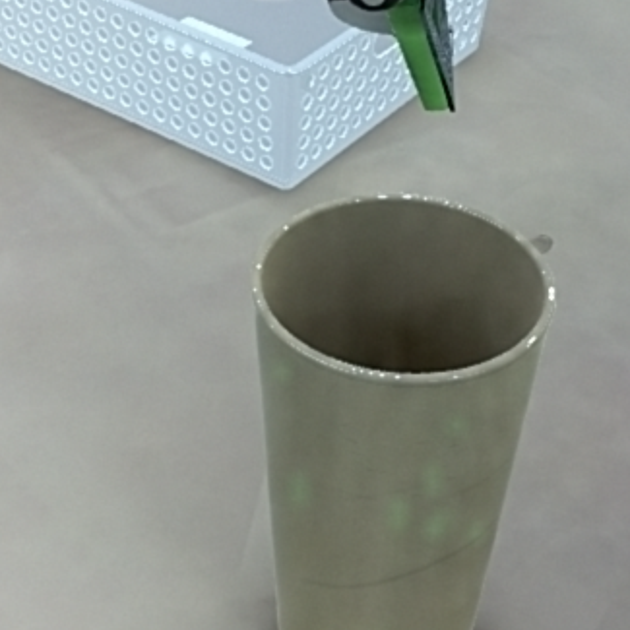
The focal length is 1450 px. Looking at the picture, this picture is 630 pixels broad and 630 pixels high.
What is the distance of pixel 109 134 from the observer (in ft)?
2.519

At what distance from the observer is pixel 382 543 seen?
0.429m

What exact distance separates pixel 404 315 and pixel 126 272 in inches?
9.25

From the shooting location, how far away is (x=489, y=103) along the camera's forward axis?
0.804 metres

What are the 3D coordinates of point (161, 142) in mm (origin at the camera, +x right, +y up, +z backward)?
(-81, 91, -763)

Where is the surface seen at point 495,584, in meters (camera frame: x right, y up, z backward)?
(0.066, -0.099, -0.538)

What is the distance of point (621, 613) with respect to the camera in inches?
20.83

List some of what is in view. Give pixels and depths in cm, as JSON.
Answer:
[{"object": "brown cup", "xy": [423, 460], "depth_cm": 40.5}]

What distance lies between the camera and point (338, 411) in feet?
1.302

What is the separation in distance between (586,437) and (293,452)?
213 millimetres

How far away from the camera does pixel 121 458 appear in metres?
0.582

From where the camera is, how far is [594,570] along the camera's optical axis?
54.4 cm

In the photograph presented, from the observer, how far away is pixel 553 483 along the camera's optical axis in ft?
1.897

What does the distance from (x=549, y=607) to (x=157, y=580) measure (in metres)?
0.142
